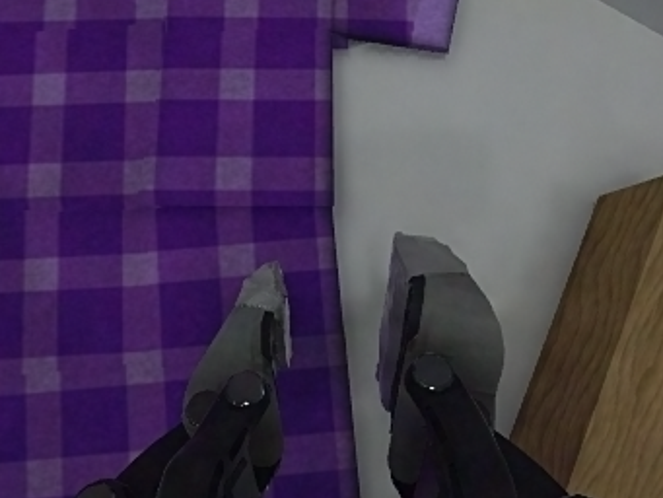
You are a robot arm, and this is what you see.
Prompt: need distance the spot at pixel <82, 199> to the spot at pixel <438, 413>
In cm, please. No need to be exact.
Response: Straight line: 16 cm.

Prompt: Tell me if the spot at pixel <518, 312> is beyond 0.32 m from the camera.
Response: No

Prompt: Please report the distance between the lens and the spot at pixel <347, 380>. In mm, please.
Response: I'd say 166 mm.

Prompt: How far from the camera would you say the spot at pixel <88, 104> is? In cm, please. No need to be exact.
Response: Depth: 17 cm.

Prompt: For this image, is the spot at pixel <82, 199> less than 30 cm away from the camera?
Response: Yes

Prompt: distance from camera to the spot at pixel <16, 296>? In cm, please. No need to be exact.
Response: I'd say 16 cm.

